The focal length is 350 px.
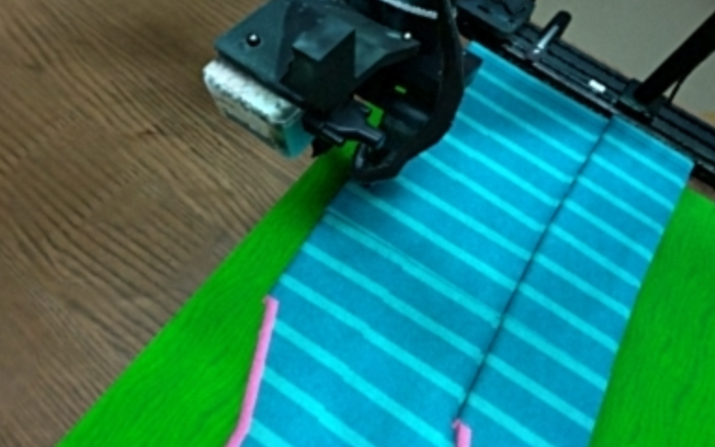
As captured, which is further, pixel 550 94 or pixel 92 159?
pixel 92 159

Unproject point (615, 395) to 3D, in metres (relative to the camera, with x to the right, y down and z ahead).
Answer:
(0.171, 0.111, 0.221)

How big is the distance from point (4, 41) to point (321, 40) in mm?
516

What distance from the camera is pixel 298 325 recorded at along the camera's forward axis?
23.6cm

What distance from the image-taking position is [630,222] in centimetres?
24.9

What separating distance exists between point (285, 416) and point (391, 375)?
0.07 m

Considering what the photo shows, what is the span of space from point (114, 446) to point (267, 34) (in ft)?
0.79

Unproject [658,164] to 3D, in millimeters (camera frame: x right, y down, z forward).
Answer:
(252, -51, 265)

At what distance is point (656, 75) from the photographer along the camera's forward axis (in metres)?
0.32

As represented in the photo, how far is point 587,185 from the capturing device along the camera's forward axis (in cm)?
25.9

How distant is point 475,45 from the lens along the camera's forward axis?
0.31 meters

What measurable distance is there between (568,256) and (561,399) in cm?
9.4

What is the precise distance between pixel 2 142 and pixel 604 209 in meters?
0.56

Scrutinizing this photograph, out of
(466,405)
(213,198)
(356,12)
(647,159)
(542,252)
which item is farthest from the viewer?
(213,198)

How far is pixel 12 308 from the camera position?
0.32 meters

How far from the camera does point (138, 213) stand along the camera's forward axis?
34.8 cm

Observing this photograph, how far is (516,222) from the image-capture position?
0.26m

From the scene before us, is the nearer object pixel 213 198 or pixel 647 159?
pixel 647 159

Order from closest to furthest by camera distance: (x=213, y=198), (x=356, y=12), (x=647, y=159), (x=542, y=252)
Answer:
(x=356, y=12)
(x=542, y=252)
(x=647, y=159)
(x=213, y=198)

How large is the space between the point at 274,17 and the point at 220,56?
0.03m

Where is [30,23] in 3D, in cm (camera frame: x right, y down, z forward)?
(-37.3, -23.7, 42.8)

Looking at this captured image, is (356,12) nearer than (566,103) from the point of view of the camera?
Yes

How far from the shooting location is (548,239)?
0.807ft
